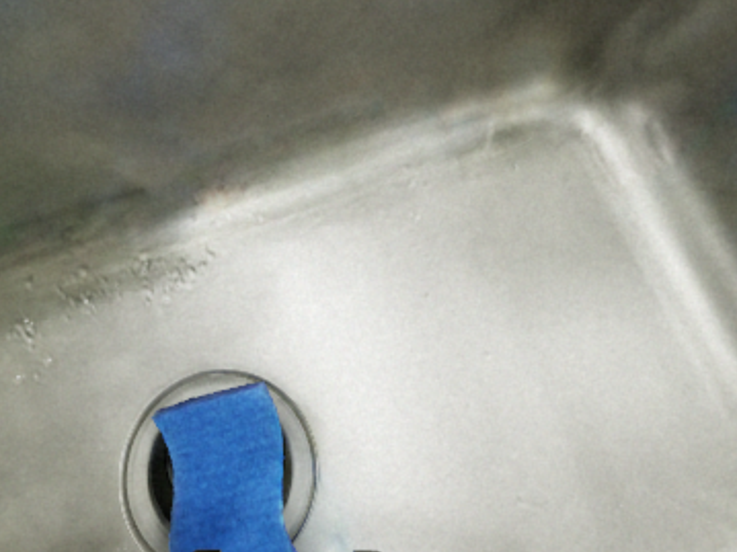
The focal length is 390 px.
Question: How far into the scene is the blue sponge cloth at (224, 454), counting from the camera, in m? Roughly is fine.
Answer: The blue sponge cloth at (224, 454) sits about 0.21 metres away.

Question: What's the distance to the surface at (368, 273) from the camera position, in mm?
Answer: 270 millimetres.

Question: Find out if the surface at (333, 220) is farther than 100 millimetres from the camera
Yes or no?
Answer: Yes.

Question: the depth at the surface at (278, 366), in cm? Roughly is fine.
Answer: I'd estimate 25 centimetres.

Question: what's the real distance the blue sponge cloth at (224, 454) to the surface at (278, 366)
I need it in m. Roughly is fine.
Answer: Just about 0.06 metres.

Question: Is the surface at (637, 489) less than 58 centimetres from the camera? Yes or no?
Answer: Yes.

